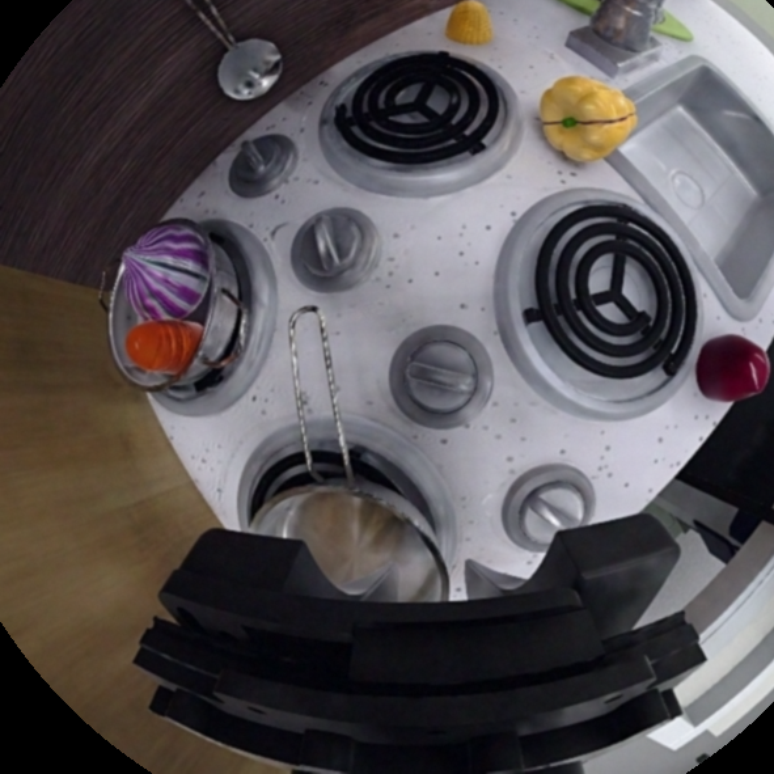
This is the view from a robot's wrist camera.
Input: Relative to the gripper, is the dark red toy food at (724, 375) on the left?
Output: No
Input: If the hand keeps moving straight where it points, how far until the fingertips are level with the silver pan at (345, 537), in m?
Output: 0.018
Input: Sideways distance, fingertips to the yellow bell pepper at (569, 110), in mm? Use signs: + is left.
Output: -76
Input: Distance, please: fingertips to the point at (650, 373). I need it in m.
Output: 0.152
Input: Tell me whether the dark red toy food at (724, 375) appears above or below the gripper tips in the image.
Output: Above
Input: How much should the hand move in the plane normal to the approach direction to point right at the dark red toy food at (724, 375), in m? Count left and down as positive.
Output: [-0.162, -0.085]
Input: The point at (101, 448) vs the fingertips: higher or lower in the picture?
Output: Higher
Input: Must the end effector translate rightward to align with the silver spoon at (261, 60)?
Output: No
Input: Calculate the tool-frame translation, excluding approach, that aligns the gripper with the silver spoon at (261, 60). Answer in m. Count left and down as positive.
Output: [0.110, -0.278]
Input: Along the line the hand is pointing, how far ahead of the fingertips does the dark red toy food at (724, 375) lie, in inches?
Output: 0.9
